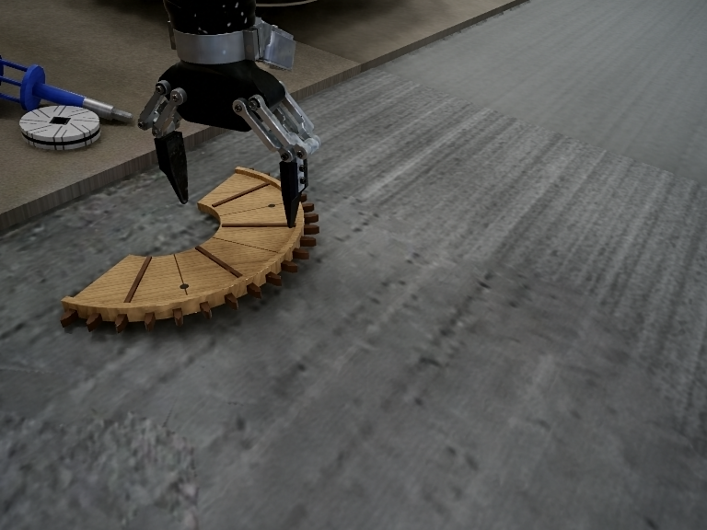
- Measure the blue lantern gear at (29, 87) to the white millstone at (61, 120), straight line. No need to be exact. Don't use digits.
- Five centimetres
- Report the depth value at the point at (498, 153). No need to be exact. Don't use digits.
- Seventy-seven centimetres
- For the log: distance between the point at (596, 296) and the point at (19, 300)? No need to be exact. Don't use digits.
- Forty-eight centimetres
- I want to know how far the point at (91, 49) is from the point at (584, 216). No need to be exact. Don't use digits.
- Sixty-seven centimetres
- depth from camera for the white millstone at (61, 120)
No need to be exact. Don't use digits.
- Sixty-three centimetres
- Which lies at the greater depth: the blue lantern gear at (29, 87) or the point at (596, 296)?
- The blue lantern gear at (29, 87)
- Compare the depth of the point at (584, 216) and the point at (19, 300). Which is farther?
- The point at (584, 216)
